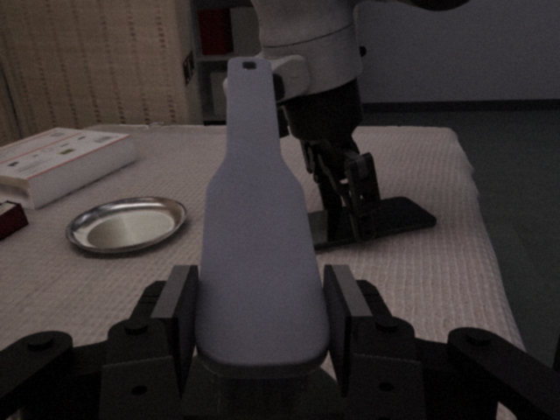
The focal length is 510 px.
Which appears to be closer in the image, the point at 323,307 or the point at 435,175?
the point at 323,307

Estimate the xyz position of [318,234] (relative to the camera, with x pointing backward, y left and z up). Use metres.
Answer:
(-0.537, -0.041, -0.026)

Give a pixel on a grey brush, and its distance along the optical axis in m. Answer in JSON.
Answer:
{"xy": [271, 338], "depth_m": 0.138}

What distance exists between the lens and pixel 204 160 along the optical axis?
2.680 feet

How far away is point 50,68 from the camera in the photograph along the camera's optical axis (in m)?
1.153

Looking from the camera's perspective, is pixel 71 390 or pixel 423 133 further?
pixel 423 133

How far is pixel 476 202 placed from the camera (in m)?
0.619

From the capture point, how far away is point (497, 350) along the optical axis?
10.4 cm

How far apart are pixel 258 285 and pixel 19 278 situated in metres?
0.443

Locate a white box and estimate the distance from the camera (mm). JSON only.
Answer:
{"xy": [38, 177], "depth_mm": 668}

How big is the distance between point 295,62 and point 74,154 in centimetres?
43.8

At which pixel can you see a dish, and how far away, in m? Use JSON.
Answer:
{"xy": [114, 233], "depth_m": 0.590}

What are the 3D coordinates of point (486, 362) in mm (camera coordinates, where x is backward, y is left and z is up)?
(-99, -40, -30)

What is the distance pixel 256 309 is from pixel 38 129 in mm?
1252

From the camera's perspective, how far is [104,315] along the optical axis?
0.447 meters

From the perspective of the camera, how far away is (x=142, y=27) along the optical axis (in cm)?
105.4

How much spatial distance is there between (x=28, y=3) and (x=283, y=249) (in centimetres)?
117.1

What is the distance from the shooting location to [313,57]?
0.435 meters

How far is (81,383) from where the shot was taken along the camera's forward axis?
0.337ft

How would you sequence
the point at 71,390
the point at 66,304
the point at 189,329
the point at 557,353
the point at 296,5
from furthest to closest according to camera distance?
the point at 557,353 > the point at 66,304 > the point at 296,5 > the point at 189,329 > the point at 71,390
